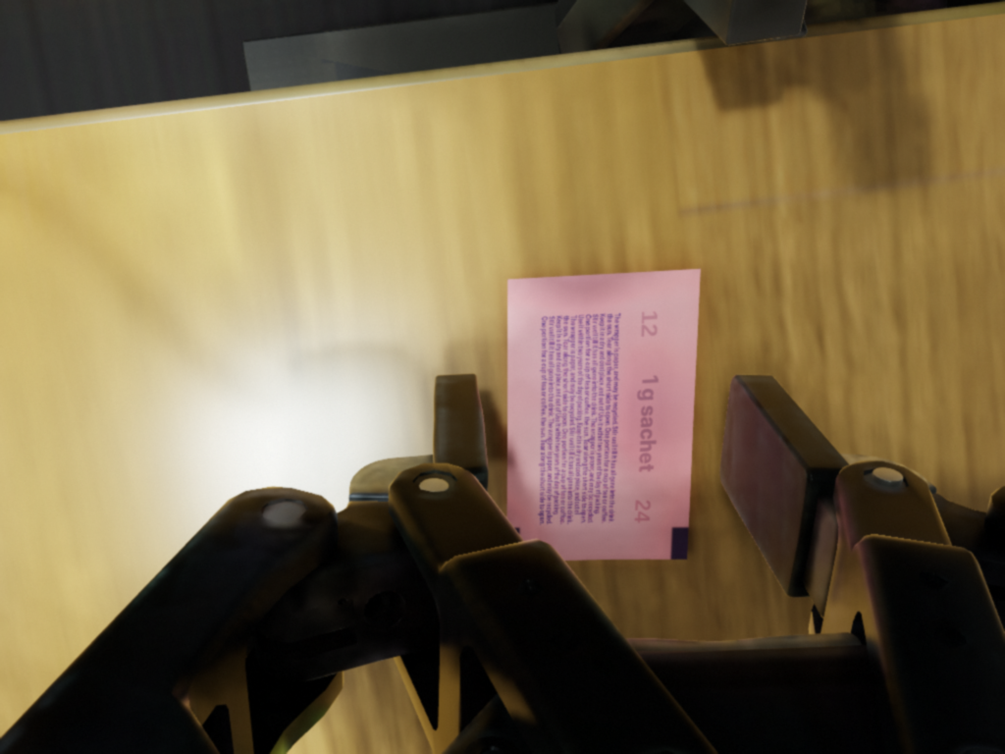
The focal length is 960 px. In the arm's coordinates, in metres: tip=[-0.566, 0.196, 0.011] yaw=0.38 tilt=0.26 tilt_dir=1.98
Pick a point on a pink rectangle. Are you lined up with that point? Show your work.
Pink rectangle: pixel (627, 351)
Going straight down, the gripper lands at: (595, 413)
Error right in the image ~ 0.005 m
Error up in the image ~ 0.011 m
Image right, in the arm's axes = (cos(yaw), sin(yaw)) = (cos(0.38), sin(0.38)) = (0.929, 0.371)
Image up, in the arm's axes = (-sin(yaw), cos(yaw)) = (-0.371, 0.929)
Move = error right * image right + error up * image up = 0.005 * (0.929, 0.371) + 0.011 * (-0.371, 0.929) = (0.001, 0.012) m
Target = tip + move = (-0.566, 0.196) + (0.001, 0.012) = (-0.565, 0.208) m
Distance to move = sqrt(0.001**2 + 0.012**2) = 0.012 m
Lined up (within 0.02 m)? 0.012 < 0.02, so yes
